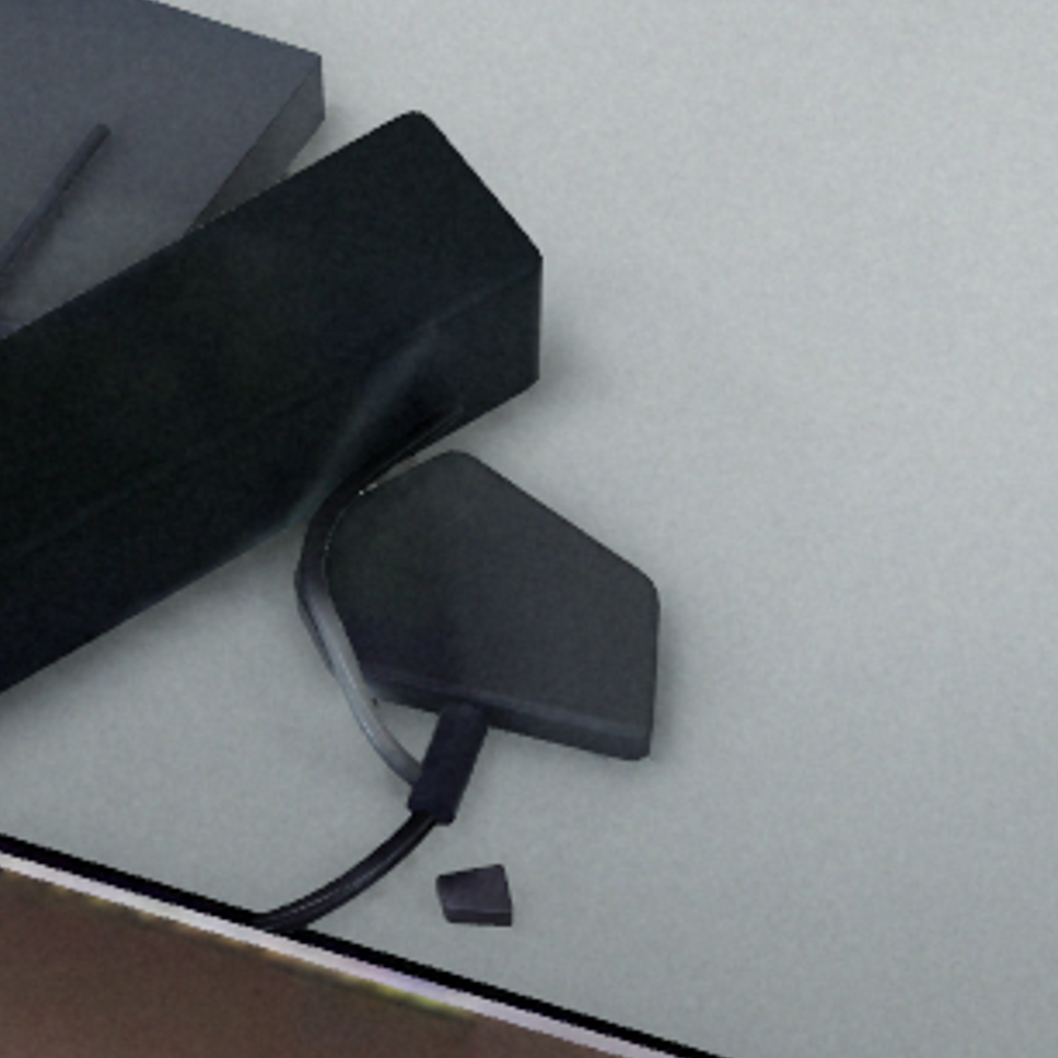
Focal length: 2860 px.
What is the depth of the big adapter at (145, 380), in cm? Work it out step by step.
Actual span ≈ 8.2 cm
Edge pixels: (92, 287), (244, 552)
Apparent span = √((244 - 92)² + (552 - 287)²) = 305 px
Distance = focal length × actual span / apparent span = 2860 × 8.2 / 305 = 76.9 cm
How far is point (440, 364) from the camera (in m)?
0.783
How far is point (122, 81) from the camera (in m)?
0.857
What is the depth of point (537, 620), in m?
0.755
